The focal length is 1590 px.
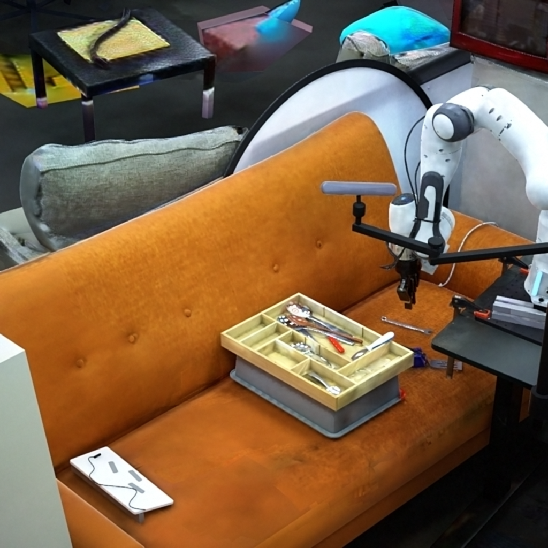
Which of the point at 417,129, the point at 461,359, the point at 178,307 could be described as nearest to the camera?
the point at 461,359

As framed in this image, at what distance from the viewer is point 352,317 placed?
4.728m

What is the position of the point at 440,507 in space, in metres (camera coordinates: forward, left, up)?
(4.651, -0.488, -0.682)

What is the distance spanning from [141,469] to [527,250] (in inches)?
46.47

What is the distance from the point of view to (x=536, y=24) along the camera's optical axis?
14.952ft

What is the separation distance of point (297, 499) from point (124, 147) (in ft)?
3.796

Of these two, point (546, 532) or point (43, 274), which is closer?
point (43, 274)

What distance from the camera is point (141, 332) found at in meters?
4.259

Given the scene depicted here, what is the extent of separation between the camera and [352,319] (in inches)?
185.58

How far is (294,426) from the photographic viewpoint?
4.252 meters

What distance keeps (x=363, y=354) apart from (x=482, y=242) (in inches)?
27.11

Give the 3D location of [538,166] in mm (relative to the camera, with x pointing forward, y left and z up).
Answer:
(3913, -652, 266)

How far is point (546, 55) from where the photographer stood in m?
4.579

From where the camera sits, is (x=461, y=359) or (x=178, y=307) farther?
(x=178, y=307)

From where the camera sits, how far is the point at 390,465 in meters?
4.213

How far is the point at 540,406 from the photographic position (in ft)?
12.739

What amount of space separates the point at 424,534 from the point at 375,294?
762 millimetres
